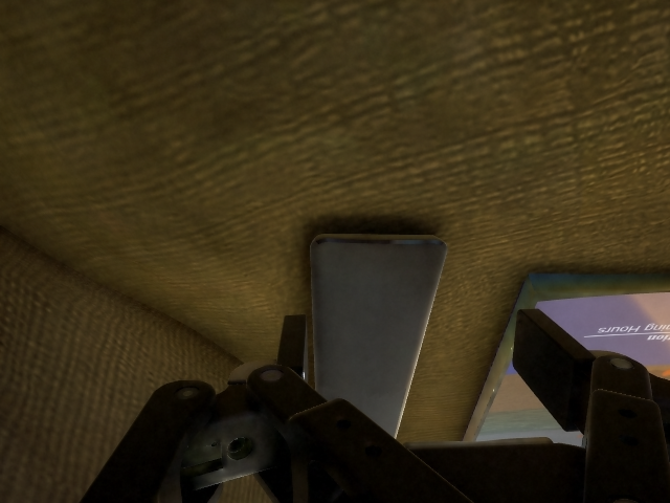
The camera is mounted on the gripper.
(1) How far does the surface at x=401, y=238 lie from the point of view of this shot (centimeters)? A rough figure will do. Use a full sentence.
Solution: The image puts the surface at x=401, y=238 at a depth of 15 cm.
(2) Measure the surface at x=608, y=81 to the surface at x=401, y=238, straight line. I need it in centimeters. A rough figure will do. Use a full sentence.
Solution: In the real scene, the surface at x=608, y=81 and the surface at x=401, y=238 are separated by 7 cm, point to point.
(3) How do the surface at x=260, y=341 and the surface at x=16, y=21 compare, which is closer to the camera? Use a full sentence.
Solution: Checking the surface at x=260, y=341 against the surface at x=16, y=21, the one with less depth is the surface at x=16, y=21.
